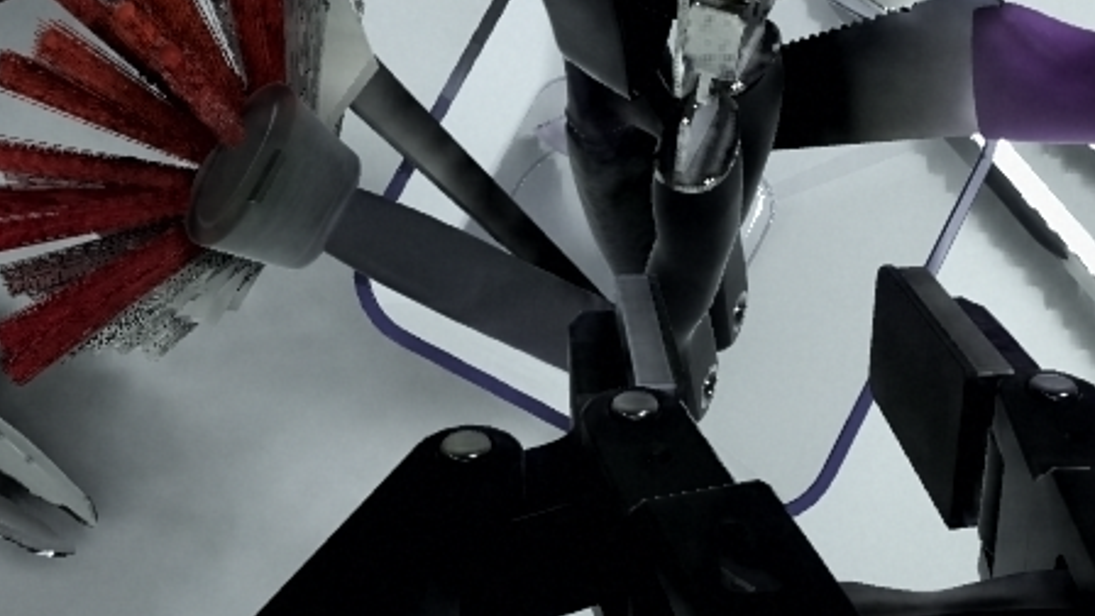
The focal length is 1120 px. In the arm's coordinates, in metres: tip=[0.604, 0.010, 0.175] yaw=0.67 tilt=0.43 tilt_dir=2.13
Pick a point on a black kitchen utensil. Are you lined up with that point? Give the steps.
Black kitchen utensil: pixel (607, 15)
Where the gripper would land: (661, 326)
Offset right in the picture ≈ -0.021 m
Offset up in the picture ≈ 0.055 m
Picture right, in the arm's axes = (cos(yaw), sin(yaw)) = (cos(0.67), sin(0.67)) = (0.784, 0.621)
Picture up, in the arm's axes = (-sin(yaw), cos(yaw)) = (-0.621, 0.784)
Move = offset right × picture right + offset up × picture up = -0.021 × (0.784, 0.621) + 0.055 × (-0.621, 0.784) = (-0.051, 0.030) m
Goal = tip + move = (0.604, 0.010) + (-0.051, 0.030) = (0.553, 0.040) m
Length of the move = √((-0.051)² + 0.030²) = 0.059 m
Lined up (within 0.02 m)? 0.059 ≥ 0.02, so no
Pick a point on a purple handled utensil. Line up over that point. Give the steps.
Purple handled utensil: pixel (1049, 81)
Where the gripper would land: (661, 326)
Offset right in the picture ≈ 0.059 m
Offset up in the picture ≈ 0.042 m
Picture right, in the arm's axes = (cos(yaw), sin(yaw)) = (cos(0.67), sin(0.67)) = (0.784, 0.621)
Picture up, in the arm's axes = (-sin(yaw), cos(yaw)) = (-0.621, 0.784)
Move = offset right × picture right + offset up × picture up = 0.059 × (0.784, 0.621) + 0.042 × (-0.621, 0.784) = (0.020, 0.070) m
Goal = tip + move = (0.604, 0.010) + (0.020, 0.070) = (0.624, 0.080) m
Length of the move = √(0.020² + 0.070²) = 0.073 m
Lined up to begin with (within 0.02 m)? 0.073 ≥ 0.02, so no
